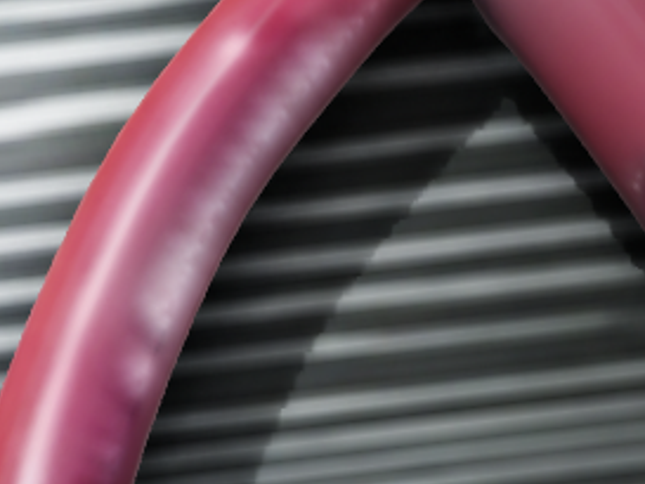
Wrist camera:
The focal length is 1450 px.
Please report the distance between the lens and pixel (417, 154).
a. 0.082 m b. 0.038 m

a

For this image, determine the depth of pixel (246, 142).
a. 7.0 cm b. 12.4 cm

a

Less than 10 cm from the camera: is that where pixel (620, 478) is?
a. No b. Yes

b

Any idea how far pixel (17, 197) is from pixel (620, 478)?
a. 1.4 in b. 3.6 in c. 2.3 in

a

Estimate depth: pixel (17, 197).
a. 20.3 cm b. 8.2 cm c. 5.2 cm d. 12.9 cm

b

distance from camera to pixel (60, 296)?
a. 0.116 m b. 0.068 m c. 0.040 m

b

